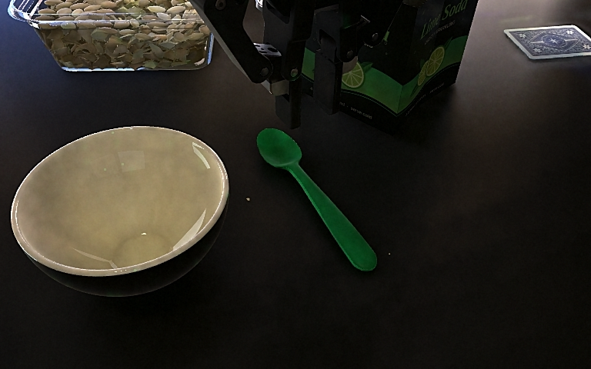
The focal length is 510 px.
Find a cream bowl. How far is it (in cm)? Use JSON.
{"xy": [117, 215], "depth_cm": 32.9}
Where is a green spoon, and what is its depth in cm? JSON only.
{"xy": [272, 141], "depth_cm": 40.9}
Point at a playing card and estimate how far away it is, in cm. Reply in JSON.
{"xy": [548, 41], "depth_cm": 55.2}
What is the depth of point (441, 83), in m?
0.47
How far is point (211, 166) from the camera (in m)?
0.31
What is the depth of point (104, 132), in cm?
31.6
